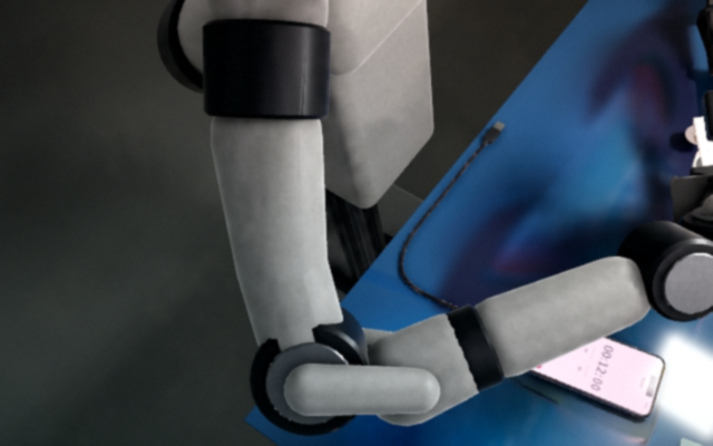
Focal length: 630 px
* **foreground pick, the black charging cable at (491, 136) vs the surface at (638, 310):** The surface at (638, 310)
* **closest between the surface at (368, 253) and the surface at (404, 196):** The surface at (368, 253)
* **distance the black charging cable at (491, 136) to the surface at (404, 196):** 63.7 cm
